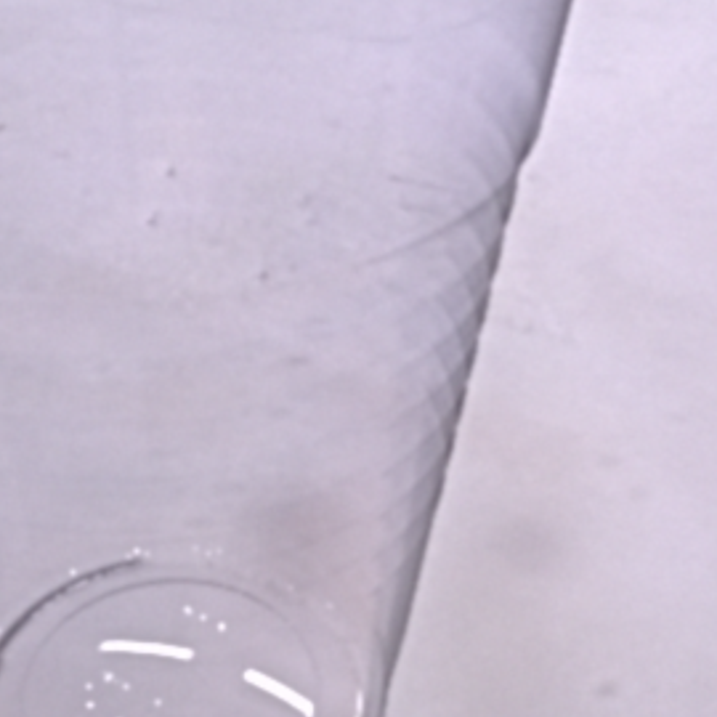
From the camera's viewpoint, is the spot at (678, 102) closer in than the spot at (527, 651)? no
The spot at (612, 636) closer than the spot at (670, 327)? yes
From where this photo was taken, how far away is the spot at (535, 551) in metres? Tell me briefly. The camera is 0.152 meters from the spot at (535, 551).
What's the as-the-crow-flies distance from the spot at (670, 327) to the spot at (535, 551) in metres? Tell me briefly. ~0.060 meters
What's the as-the-crow-flies distance from the spot at (678, 102) to the spot at (612, 636) in metres? Tell me briefly. My estimate is 0.162 meters.
